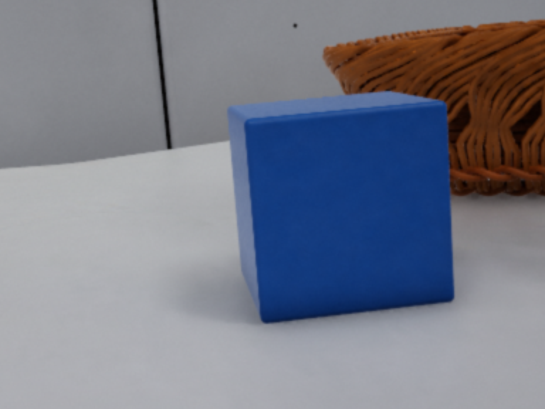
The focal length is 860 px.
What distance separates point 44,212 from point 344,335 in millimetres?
220

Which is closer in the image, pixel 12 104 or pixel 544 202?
pixel 544 202

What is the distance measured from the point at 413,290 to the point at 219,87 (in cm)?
43.7

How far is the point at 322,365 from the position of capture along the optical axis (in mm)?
180

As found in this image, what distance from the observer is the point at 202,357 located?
190 mm

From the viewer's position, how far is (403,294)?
21.1 centimetres

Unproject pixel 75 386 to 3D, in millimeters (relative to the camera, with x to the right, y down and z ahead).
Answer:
(-41, 38, 178)

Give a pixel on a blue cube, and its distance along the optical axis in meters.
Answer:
[320, 226], 0.205 meters

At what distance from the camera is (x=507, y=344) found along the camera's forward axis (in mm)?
184

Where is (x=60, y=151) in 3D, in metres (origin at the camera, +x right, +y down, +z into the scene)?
(-0.144, -0.036, 0.575)

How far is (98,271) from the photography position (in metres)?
0.270

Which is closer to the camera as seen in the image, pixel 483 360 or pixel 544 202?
pixel 483 360

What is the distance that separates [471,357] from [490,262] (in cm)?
7.4

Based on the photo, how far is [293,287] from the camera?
8.14 inches

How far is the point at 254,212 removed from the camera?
0.202 metres

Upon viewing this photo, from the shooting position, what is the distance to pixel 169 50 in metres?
0.605

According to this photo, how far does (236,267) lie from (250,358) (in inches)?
3.04
